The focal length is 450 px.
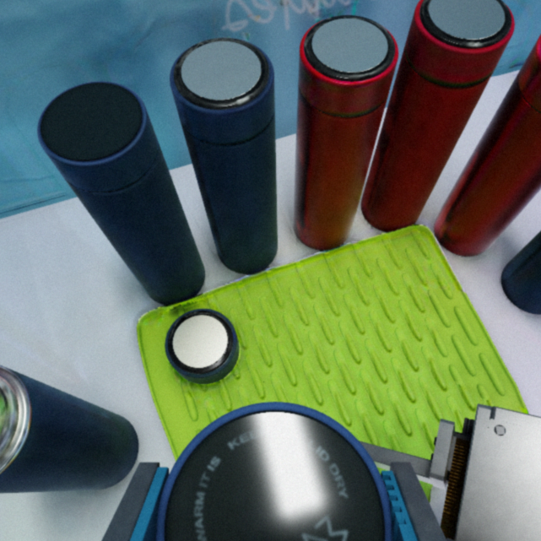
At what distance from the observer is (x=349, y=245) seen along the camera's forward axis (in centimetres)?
47.2

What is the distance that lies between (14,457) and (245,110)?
219 mm

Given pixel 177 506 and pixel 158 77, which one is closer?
pixel 177 506

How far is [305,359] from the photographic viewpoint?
0.422 m

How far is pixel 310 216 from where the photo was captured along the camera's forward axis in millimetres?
423

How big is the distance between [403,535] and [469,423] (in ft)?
0.441

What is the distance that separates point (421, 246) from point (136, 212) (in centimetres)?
29.4

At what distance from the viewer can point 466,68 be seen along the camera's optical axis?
0.294m

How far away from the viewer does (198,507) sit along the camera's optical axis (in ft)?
0.390

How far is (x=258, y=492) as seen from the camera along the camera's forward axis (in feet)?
0.395

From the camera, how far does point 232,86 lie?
0.272 m

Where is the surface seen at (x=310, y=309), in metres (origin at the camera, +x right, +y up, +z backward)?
(0.039, -0.039, -0.444)

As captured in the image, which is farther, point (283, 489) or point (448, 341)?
point (448, 341)

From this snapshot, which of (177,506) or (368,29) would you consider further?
(368,29)

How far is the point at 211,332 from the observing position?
0.399m

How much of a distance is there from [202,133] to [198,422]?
248 millimetres

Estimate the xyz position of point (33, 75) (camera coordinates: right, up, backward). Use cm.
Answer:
(-19.8, 16.3, -39.3)
